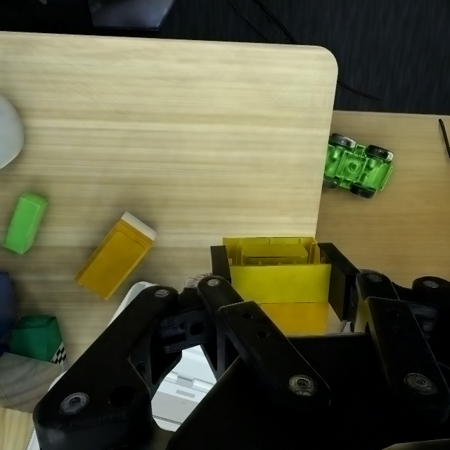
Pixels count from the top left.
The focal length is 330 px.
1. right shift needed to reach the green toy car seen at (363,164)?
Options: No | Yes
Yes
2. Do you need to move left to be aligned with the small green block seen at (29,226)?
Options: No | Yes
Yes
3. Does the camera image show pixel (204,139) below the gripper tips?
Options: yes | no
no
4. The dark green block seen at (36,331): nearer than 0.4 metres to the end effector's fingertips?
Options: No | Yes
Yes
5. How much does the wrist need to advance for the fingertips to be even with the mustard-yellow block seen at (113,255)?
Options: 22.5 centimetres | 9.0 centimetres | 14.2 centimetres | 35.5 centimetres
9.0 centimetres
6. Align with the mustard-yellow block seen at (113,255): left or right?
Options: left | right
left
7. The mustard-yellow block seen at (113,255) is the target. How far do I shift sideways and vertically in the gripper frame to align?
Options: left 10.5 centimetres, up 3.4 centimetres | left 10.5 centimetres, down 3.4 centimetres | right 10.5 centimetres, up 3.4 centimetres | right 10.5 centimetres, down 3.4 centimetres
left 10.5 centimetres, down 3.4 centimetres
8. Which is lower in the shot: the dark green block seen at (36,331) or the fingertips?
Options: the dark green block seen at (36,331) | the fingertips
the dark green block seen at (36,331)
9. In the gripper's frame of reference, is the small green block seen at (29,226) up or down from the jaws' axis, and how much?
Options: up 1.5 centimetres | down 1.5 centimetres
down 1.5 centimetres
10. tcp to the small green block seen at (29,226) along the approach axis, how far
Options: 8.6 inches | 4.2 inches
4.2 inches
